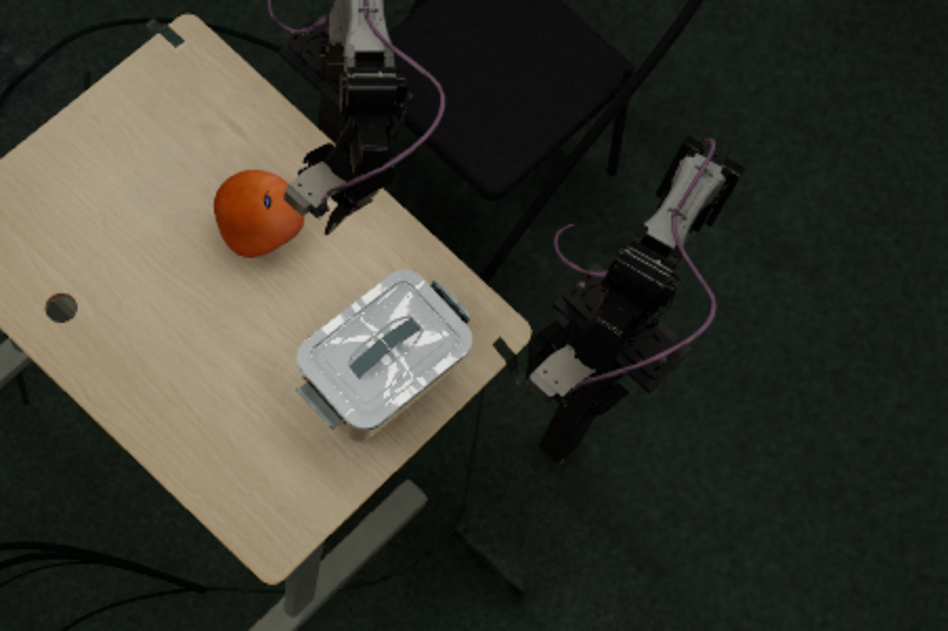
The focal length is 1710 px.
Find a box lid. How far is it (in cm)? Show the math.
Position in the image: (378, 378)
Edges: (325, 396), (444, 300)
Size in pixels = √((444 − 325)² + (396 − 300)²) = 153 px
True size ≈ 23.8 cm
Depth = focal length × true size ÷ size in pixels = 1710 × 23.8 ÷ 153 = 266.0 cm
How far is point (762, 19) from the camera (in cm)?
361.9
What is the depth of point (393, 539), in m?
3.225
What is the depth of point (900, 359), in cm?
343.1
